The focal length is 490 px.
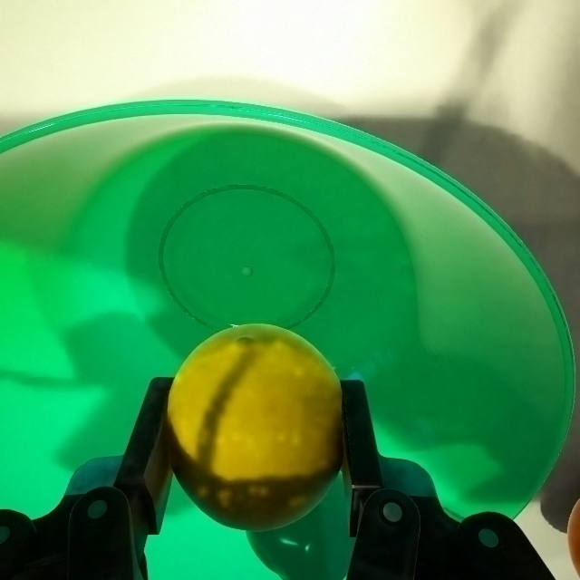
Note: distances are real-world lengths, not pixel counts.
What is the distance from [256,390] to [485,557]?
0.192 ft

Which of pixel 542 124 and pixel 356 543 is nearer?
pixel 356 543

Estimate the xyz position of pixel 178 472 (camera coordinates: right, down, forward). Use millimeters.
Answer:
(-29, 48, 127)

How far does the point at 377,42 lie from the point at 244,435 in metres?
0.115

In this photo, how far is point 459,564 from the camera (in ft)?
0.326

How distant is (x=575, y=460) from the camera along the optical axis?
9.40 inches

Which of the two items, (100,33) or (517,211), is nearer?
(100,33)

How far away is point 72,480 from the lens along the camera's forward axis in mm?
115

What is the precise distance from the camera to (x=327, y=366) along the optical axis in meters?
0.135

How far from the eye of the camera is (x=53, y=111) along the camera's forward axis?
151mm

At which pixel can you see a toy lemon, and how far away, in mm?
(284, 431), 117 mm

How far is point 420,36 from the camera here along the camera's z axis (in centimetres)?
13.9

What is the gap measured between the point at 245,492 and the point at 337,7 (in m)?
0.132

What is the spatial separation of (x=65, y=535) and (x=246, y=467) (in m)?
0.041

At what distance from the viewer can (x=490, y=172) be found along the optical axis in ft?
0.527

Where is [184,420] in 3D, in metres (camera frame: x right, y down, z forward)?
(-0.026, 0.032, 0.121)

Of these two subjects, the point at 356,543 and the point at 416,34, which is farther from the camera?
the point at 416,34

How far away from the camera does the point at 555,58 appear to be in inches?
5.60
